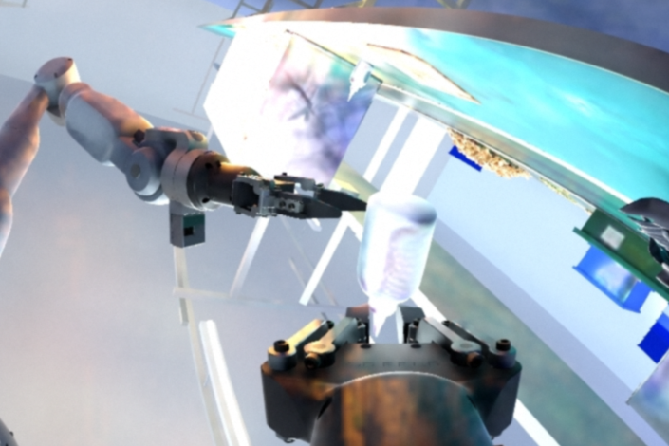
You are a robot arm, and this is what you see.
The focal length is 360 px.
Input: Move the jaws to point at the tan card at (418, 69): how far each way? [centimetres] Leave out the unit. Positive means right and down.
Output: [6.8, -27.8]
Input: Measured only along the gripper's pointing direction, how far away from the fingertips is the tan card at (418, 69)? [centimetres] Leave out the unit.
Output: 30.4
